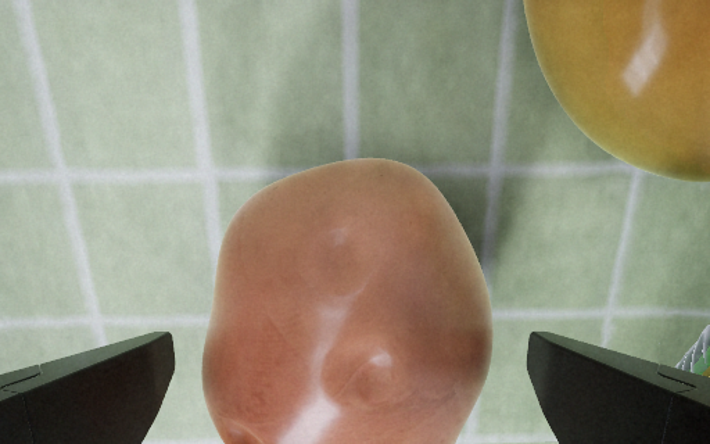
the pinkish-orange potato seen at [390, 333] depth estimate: 0.100 meters
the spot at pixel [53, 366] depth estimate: 0.100 meters
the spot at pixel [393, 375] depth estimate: 0.102 meters
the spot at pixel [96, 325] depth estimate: 0.172 meters
